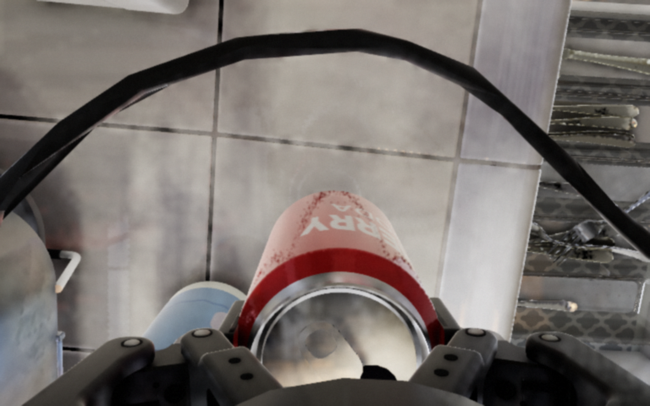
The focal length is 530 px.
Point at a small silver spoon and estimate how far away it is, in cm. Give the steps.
Location: (537, 303)
Endpoints: (523, 300), (577, 307)
Apparent size = √((577 − 523)² + (307 − 300)²) = 54 px
True size ≈ 6.3 cm
Distance from the camera = focal length × true size ÷ apparent size = 530 × 6.3 ÷ 54 = 61.8 cm
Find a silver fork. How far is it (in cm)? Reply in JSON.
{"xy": [586, 228], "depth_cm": 55.9}
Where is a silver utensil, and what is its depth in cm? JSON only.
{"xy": [537, 227], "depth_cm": 54.7}
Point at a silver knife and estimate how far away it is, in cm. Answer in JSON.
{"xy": [632, 65], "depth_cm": 53.3}
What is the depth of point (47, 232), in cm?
34.1
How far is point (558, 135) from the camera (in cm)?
53.7
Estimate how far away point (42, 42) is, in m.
0.316
